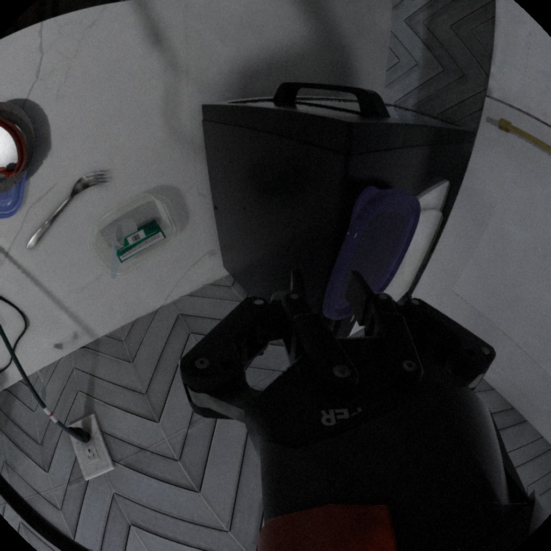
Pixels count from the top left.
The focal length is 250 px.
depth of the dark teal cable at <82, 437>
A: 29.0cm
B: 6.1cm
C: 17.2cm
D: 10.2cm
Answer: A
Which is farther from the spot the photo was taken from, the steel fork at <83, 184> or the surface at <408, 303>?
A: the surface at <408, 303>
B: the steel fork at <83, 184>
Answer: B
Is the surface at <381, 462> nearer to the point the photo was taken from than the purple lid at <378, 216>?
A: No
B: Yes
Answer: B
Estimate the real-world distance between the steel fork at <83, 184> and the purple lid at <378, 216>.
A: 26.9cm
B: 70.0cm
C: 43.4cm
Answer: C
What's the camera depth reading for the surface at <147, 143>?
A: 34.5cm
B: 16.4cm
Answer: A
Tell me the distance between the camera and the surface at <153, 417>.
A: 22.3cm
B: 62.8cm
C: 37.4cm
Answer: C
